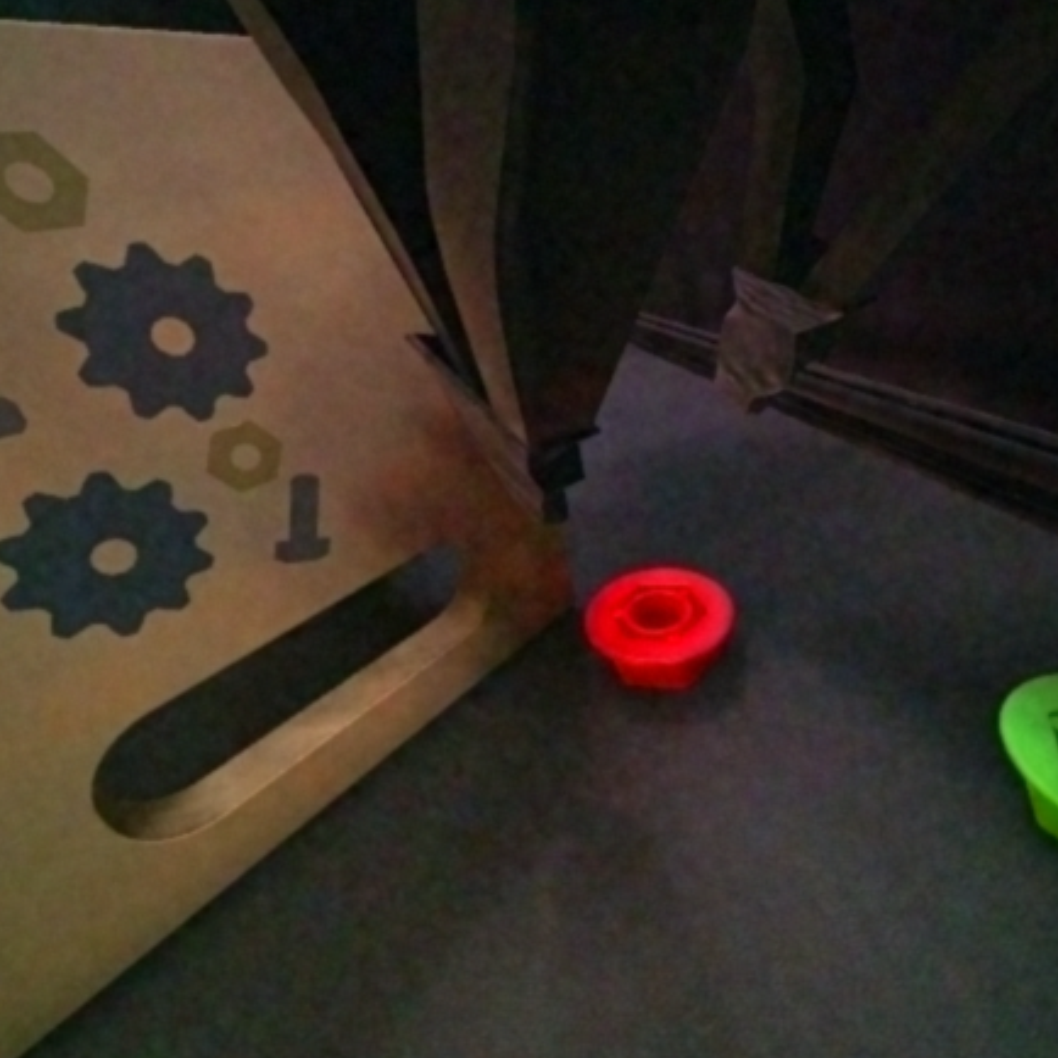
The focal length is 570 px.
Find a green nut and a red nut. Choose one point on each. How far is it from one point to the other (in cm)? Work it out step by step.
Green nut: at (1051, 737), depth ≈ 9.1 cm
Red nut: at (683, 622), depth ≈ 12.9 cm
Gap in the image plane ≈ 5.3 cm
Depth gap = 12.9 − 9.1 = 3.8 cm
Total distance = √(gap in the image plane² + depth gap²) = √(5.3² + 3.8²) = 6.5 cm
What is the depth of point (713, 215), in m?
0.33
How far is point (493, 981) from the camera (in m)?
0.09
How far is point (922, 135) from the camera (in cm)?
8.8
